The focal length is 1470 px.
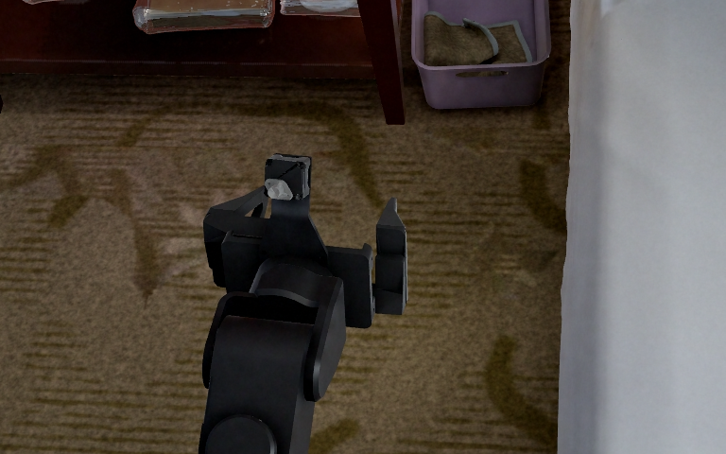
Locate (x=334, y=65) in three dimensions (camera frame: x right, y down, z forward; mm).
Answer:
(-34, -188, 1722)

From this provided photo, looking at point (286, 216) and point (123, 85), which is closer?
point (286, 216)

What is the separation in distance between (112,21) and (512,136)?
0.51 metres

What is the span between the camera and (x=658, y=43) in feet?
3.77

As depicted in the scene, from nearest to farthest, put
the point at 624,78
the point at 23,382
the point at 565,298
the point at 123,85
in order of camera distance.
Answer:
the point at 624,78, the point at 565,298, the point at 23,382, the point at 123,85

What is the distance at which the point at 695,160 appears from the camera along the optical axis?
1.08 meters

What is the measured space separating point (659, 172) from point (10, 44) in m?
0.98

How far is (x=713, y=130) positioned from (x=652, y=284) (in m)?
0.14

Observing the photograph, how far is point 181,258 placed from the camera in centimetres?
171.3

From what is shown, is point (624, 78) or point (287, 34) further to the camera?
point (287, 34)

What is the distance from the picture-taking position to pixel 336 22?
1759 mm

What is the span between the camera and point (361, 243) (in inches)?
66.97

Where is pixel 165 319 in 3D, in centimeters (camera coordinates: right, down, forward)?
(-22.3, 10.4, 166.8)

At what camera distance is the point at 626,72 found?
1.14 meters

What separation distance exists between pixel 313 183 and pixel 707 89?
718 millimetres

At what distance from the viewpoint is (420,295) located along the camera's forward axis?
1653mm

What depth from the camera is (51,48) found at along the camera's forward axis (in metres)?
1.78

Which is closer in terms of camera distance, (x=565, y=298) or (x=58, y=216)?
(x=565, y=298)

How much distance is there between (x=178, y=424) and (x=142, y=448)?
46 mm

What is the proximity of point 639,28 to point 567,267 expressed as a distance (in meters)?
0.21

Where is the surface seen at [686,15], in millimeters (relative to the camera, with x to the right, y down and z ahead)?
(255, -166, 1160)

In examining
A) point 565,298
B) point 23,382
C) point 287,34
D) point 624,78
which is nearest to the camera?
point 624,78

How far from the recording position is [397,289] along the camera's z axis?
3.333 ft
